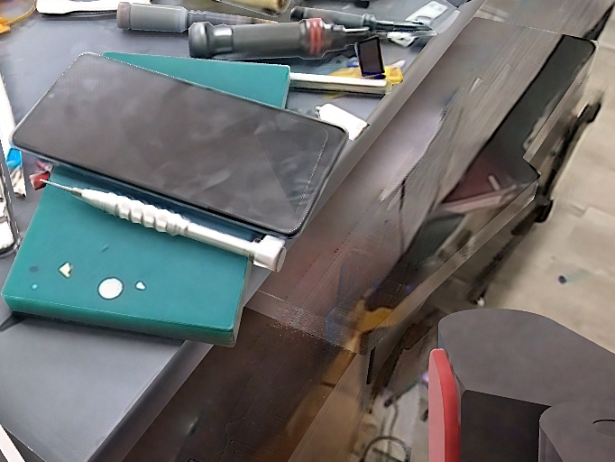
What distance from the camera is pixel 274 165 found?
407 mm

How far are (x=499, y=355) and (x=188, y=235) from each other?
238 millimetres

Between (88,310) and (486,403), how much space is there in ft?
0.84

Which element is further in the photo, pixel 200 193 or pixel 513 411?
pixel 200 193

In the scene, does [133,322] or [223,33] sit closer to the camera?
[133,322]

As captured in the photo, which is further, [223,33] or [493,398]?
[223,33]

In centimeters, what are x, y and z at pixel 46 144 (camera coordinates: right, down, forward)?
(-13.0, -4.3, 41.3)

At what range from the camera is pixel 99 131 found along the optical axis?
0.42m

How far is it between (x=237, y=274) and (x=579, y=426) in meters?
0.26

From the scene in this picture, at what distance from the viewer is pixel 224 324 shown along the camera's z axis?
0.36 m

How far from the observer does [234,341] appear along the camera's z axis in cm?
37.3

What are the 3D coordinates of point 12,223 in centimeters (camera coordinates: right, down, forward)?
(-14.8, -0.4, 41.4)

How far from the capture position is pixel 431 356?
177mm

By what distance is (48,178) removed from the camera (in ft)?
1.39

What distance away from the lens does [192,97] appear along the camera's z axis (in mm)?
433

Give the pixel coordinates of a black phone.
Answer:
[169,165]

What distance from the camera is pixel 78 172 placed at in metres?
0.41

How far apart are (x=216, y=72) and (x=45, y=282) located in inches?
6.05
